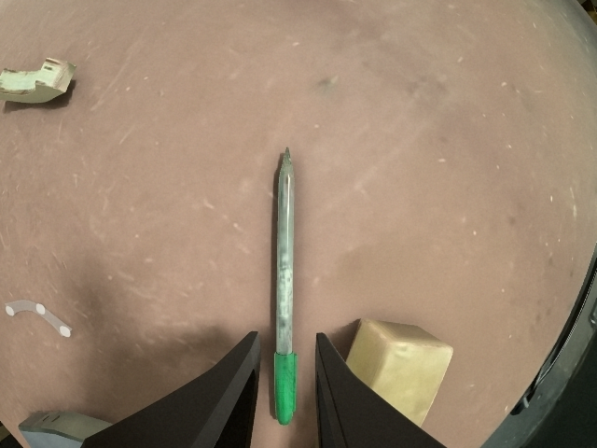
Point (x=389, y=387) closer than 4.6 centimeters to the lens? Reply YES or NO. NO.
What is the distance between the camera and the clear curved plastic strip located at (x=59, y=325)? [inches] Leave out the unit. 4.8
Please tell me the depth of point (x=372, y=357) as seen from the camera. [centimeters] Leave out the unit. 10.4
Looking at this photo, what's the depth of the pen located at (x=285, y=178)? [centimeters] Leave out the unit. 12.8
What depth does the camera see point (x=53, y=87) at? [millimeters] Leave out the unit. 108
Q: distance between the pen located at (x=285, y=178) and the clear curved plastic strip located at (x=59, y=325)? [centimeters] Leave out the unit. 16.9
